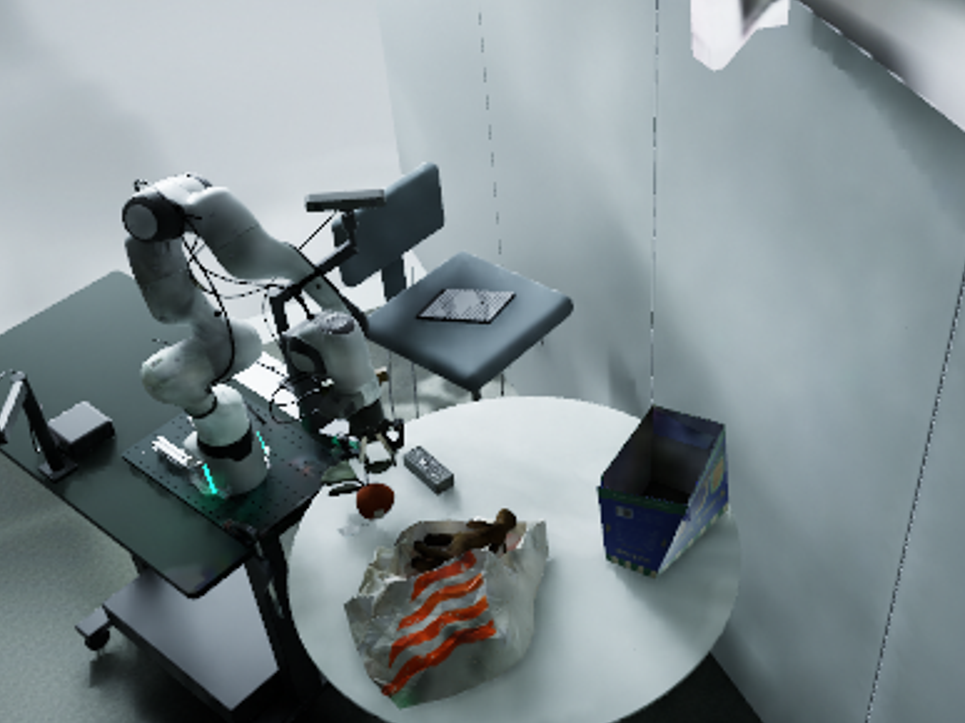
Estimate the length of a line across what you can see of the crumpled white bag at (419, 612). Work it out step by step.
Physical span ≈ 37.4 cm
Endpoints: (349, 630), (541, 582)
Span in pixels = sqrt((541 - 349)^2 + (630 - 582)^2) = 198 px
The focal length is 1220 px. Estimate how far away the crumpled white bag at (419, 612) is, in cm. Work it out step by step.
Distance from the camera = focal length * physical span / span in pixels = 1220 * 37.4 / 198 = 230.4 cm
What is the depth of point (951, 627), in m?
2.359
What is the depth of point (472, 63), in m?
3.721
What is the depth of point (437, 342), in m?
3.307
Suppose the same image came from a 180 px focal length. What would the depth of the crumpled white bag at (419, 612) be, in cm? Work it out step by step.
Distance from the camera = focal length * physical span / span in pixels = 180 * 37.4 / 198 = 34.0 cm
